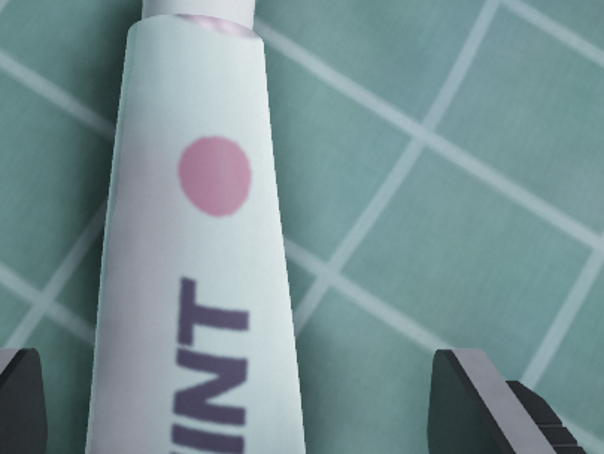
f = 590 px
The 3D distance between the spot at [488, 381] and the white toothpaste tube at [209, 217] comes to 52 millimetres.
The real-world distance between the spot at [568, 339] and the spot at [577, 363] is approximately 5 millimetres.
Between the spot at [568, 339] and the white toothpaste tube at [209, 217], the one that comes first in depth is the white toothpaste tube at [209, 217].
